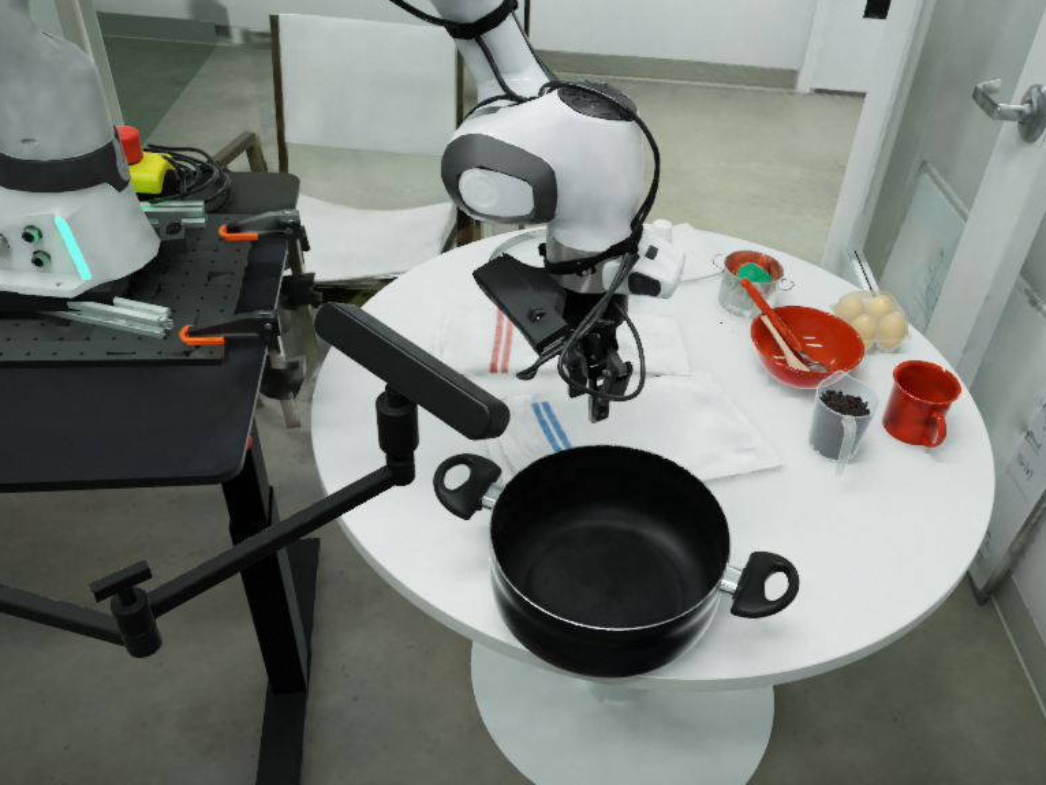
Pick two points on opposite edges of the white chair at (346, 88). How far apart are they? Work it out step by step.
Physical size ≈ 43.7 cm
Opposite edges: (274, 93), (464, 81)
Size in pixels = sqrt((464 - 274)^2 + (93 - 81)^2) = 190 px
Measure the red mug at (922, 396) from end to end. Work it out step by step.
Physical size ≈ 11.4 cm
Opposite edges: (911, 444), (931, 363)
Size in pixels = sqrt((931 - 911)^2 + (444 - 363)^2) = 83 px
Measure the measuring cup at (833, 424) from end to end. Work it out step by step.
Physical size ≈ 10.9 cm
Opposite edges: (819, 455), (856, 379)
Size in pixels = sqrt((856 - 819)^2 + (455 - 379)^2) = 85 px
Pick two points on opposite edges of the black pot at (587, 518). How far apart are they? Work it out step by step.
Physical size ≈ 25.3 cm
Opposite edges: (493, 595), (708, 487)
Size in pixels = sqrt((708 - 493)^2 + (595 - 487)^2) = 241 px
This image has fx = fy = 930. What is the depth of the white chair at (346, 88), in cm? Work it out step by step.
Distance from the camera = focal length * physical size / size in pixels = 930 * 43.7 / 190 = 213.9 cm
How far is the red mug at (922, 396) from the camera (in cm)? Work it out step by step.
Distance from the camera = focal length * physical size / size in pixels = 930 * 11.4 / 83 = 127.7 cm
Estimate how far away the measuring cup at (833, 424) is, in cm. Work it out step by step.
Distance from the camera = focal length * physical size / size in pixels = 930 * 10.9 / 85 = 119.3 cm
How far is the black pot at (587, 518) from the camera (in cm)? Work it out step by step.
Distance from the camera = focal length * physical size / size in pixels = 930 * 25.3 / 241 = 97.6 cm
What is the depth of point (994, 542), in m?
1.923
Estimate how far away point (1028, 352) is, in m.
1.840
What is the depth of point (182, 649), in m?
1.667
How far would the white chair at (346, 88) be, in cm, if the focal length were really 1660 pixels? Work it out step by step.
Distance from the camera = focal length * physical size / size in pixels = 1660 * 43.7 / 190 = 381.8 cm
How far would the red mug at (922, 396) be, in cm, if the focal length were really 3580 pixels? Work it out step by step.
Distance from the camera = focal length * physical size / size in pixels = 3580 * 11.4 / 83 = 491.7 cm
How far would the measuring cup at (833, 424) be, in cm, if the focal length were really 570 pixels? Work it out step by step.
Distance from the camera = focal length * physical size / size in pixels = 570 * 10.9 / 85 = 73.1 cm
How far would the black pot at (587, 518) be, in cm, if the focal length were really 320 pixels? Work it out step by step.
Distance from the camera = focal length * physical size / size in pixels = 320 * 25.3 / 241 = 33.6 cm
